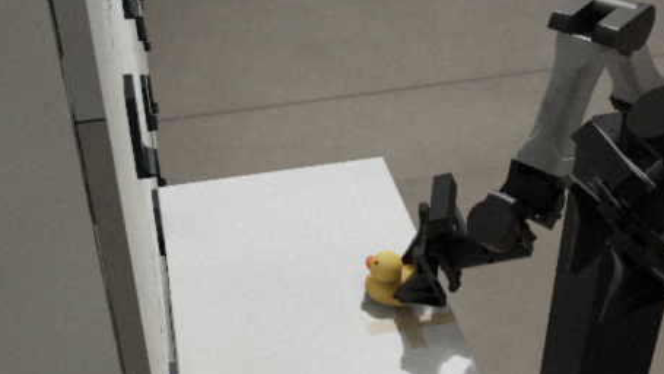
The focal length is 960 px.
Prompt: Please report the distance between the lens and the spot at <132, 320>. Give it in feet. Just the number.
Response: 2.4

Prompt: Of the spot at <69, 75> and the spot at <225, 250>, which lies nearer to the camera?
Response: spot at <69, 75>

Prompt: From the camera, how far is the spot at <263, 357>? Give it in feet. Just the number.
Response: 4.3

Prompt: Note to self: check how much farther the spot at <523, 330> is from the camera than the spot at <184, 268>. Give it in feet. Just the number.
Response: 3.1

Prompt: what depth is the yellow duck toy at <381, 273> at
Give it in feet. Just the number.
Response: 4.5

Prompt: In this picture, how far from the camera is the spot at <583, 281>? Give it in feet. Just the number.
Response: 5.7

